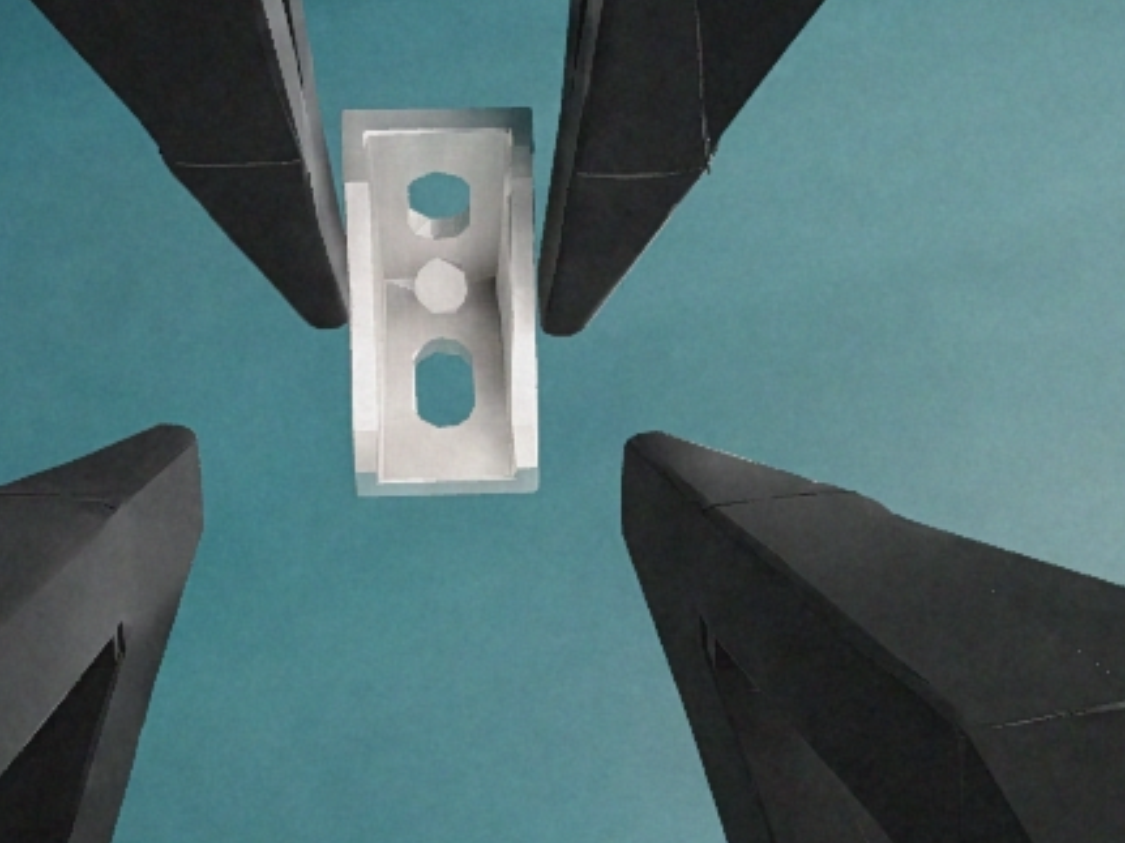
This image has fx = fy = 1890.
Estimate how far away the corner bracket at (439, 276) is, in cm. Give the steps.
Actual size: about 3.9 cm
Opposite edges: (437, 109), (442, 495)
Size in the image = sqrt((442 - 437)^2 + (495 - 109)^2) = 386 px
Distance = focal length * actual size / size in the image = 1890 * 3.9 / 386 = 19.1 cm
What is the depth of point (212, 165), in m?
0.163
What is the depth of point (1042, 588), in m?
0.113
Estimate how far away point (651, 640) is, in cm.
27.2
